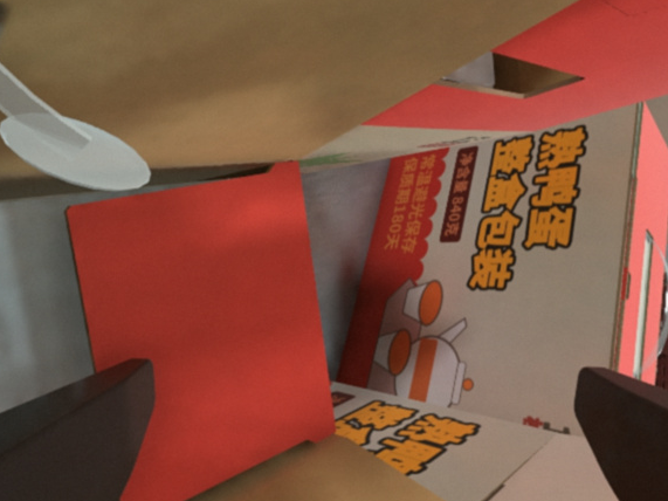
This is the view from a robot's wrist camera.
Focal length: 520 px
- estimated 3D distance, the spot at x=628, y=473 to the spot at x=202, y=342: 9 cm
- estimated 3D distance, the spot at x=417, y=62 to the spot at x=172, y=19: 5 cm
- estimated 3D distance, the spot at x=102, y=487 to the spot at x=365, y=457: 8 cm
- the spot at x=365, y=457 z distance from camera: 15 cm
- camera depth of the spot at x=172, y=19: 6 cm
